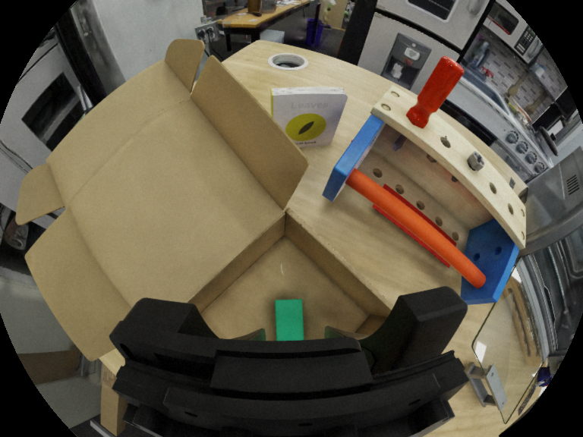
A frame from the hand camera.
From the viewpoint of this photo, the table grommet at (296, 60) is 41.1 centimeters away.
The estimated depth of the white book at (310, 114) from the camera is 23.3 centimeters.
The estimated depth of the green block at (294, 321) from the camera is 19.8 centimeters.
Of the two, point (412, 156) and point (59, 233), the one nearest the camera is point (59, 233).
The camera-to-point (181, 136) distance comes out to 15.8 centimeters.
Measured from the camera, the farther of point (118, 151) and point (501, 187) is point (501, 187).
